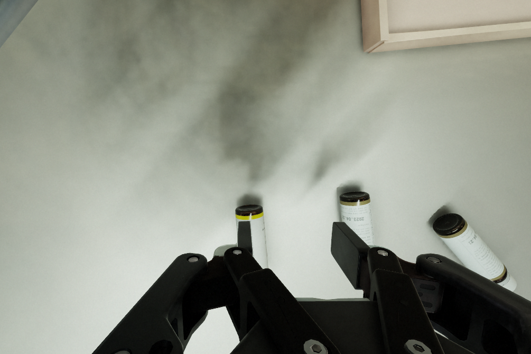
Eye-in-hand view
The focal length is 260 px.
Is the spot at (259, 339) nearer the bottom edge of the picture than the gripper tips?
Yes.
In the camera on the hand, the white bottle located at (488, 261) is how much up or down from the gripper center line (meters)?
Seen from the wrist camera, the white bottle located at (488, 261) sits off the gripper axis vertically, at 0.044 metres down.
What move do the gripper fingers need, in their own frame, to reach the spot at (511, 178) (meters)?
The three-part move needed to put the fingertips on the spot at (511, 178) is 0.212 metres right, 0.020 metres up and 0.068 metres forward.
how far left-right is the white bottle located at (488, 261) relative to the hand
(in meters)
The lateral shift required before the jaws line up with the white bottle located at (488, 261) is 0.174 metres right.
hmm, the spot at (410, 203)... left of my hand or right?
The spot at (410, 203) lies to the gripper's right.
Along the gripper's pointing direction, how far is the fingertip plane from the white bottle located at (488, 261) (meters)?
Along where the gripper points, the separation between its tips and the white bottle located at (488, 261) is 0.038 metres.
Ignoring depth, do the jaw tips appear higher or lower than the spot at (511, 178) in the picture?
The jaw tips are lower in the picture.
